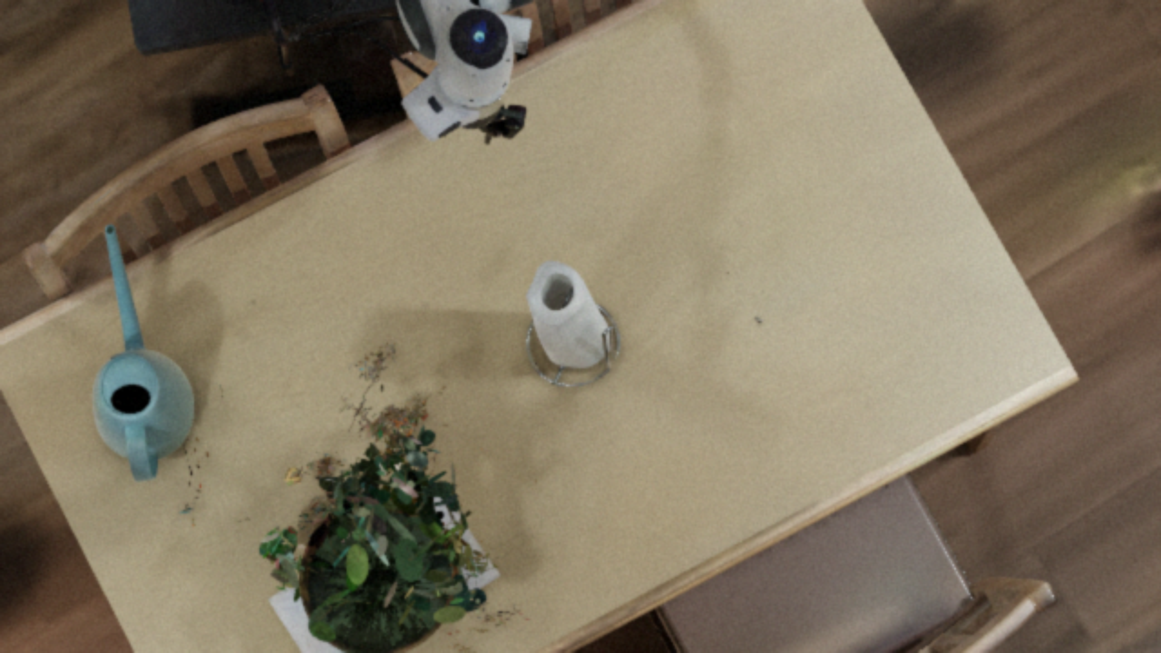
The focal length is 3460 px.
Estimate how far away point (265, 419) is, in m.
4.708
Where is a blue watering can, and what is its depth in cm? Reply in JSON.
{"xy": [142, 401], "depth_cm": 471.0}
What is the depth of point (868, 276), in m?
4.738
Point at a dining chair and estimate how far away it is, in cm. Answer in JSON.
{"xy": [305, 109], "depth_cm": 468.8}
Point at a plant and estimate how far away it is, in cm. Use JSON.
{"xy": [396, 557], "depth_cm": 447.0}
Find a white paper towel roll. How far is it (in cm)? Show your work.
Location: (577, 321)
Endpoints: (537, 331), (593, 300)
Apparent span = sqrt((593 - 537)^2 + (331 - 300)^2) = 64 px
Real span ≈ 8.4 cm
Distance = focal length * real span / apparent span = 3460 * 8.4 / 64 = 454.1 cm
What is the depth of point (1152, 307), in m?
5.474
